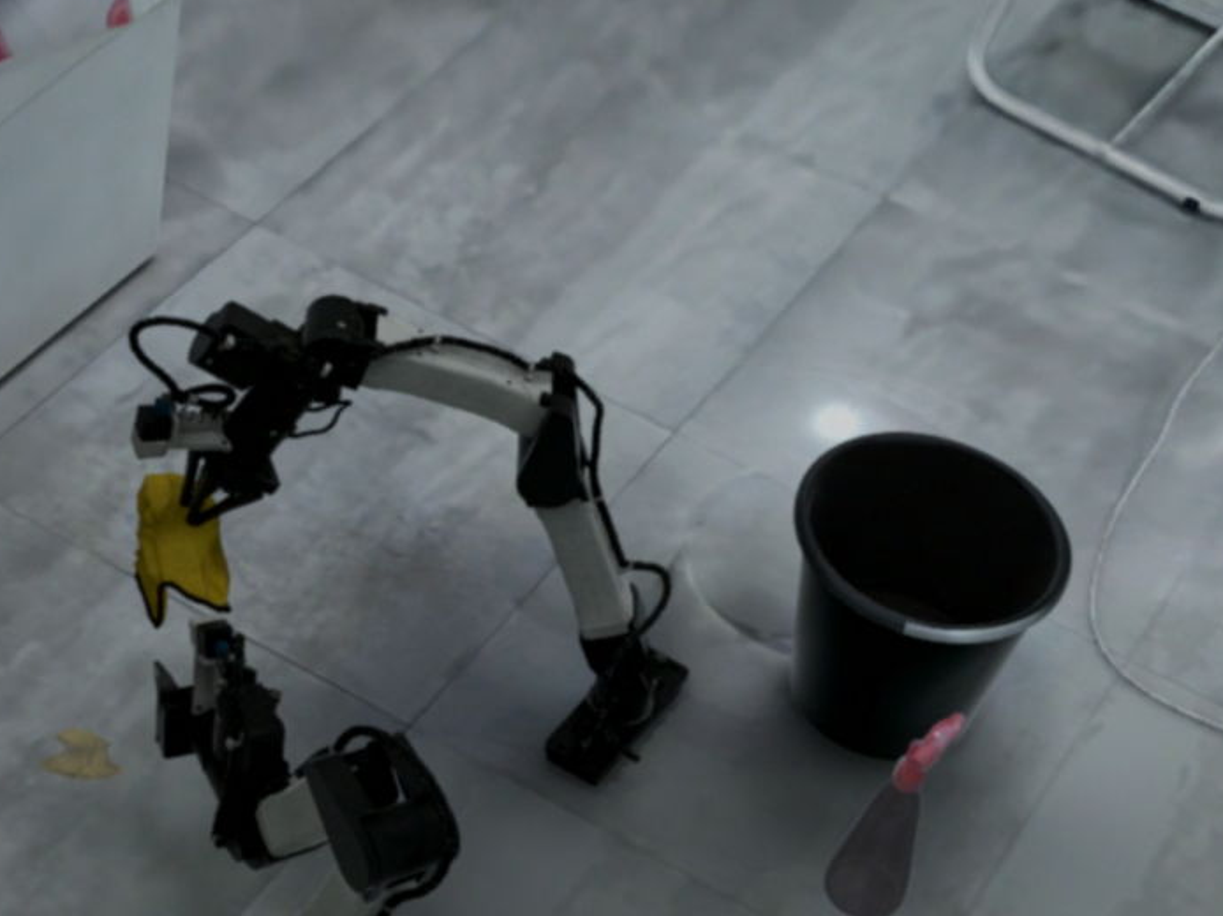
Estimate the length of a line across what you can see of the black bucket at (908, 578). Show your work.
Physical span ≈ 27.5 cm
Edge pixels: (798, 594), (1060, 599)
Span in pixels = √((1060 − 798)² + (599 − 594)²) = 262 px
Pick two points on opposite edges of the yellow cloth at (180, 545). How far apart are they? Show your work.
Physical span ≈ 8.6 cm
Edge pixels: (135, 554), (219, 539)
Span in pixels = √((219 − 135)² + (554 − 539)²) = 85 px
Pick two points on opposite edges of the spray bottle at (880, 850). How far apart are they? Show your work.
Physical span ≈ 7.5 cm
Edge pixels: (845, 833), (912, 866)
Span in pixels = √((912 − 845)² + (866 − 833)²) = 75 px
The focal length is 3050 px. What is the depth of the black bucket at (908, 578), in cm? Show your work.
Distance from the camera = focal length × physical span ÷ span in pixels = 3050 × 27.5 ÷ 262 = 320.1 cm
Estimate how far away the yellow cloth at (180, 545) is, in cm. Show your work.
Distance from the camera = focal length × physical span ÷ span in pixels = 3050 × 8.6 ÷ 85 = 308.6 cm
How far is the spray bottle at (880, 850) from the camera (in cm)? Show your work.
Distance from the camera = focal length × physical span ÷ span in pixels = 3050 × 7.5 ÷ 75 = 305.0 cm
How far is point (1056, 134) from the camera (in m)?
4.233
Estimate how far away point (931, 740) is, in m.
3.006
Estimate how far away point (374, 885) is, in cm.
256.4
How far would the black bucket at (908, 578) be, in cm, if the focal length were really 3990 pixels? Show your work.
Distance from the camera = focal length × physical span ÷ span in pixels = 3990 × 27.5 ÷ 262 = 418.8 cm
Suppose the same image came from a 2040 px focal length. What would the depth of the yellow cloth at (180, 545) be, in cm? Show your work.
Distance from the camera = focal length × physical span ÷ span in pixels = 2040 × 8.6 ÷ 85 = 206.4 cm
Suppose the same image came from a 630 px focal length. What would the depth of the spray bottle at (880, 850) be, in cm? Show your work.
Distance from the camera = focal length × physical span ÷ span in pixels = 630 × 7.5 ÷ 75 = 63.0 cm
